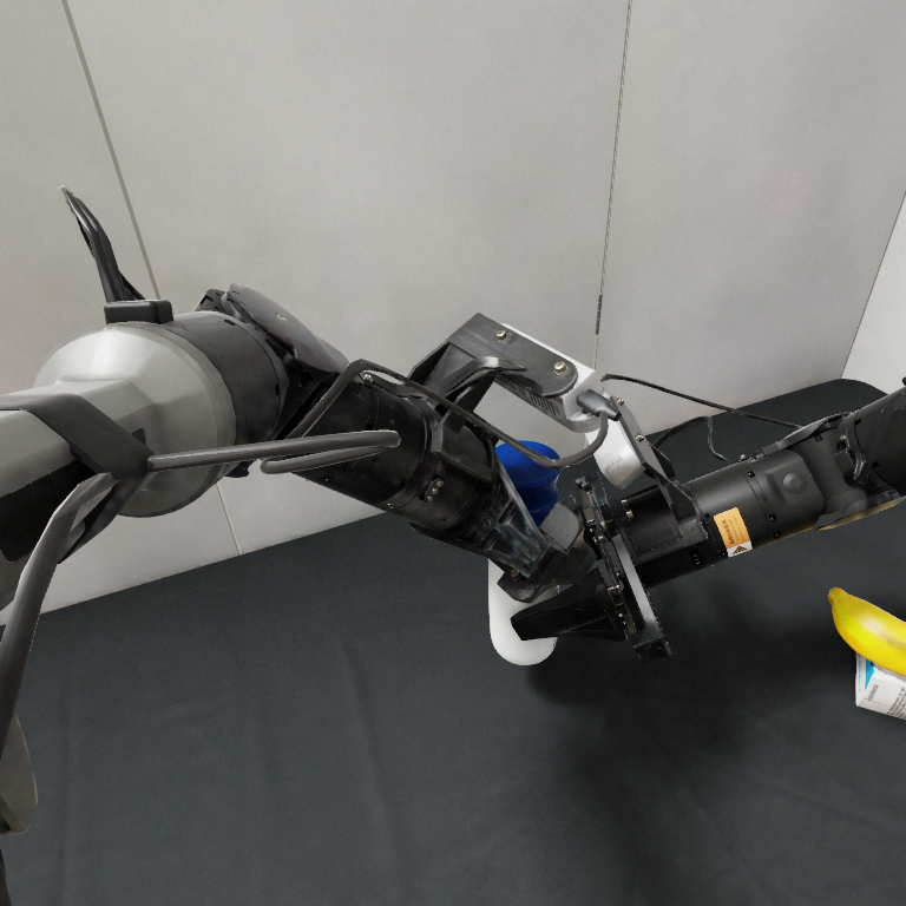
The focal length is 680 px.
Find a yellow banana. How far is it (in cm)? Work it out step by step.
Position in the image: (890, 648)
Edges: (857, 652), (881, 609)
Span in pixels = √((881 − 857)² + (652 − 609)²) = 49 px
Actual span ≈ 3.6 cm
Depth = focal length × actual span ÷ span in pixels = 680 × 3.6 ÷ 49 = 50.0 cm
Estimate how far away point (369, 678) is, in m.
0.558
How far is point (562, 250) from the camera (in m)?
0.640
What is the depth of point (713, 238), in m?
0.704
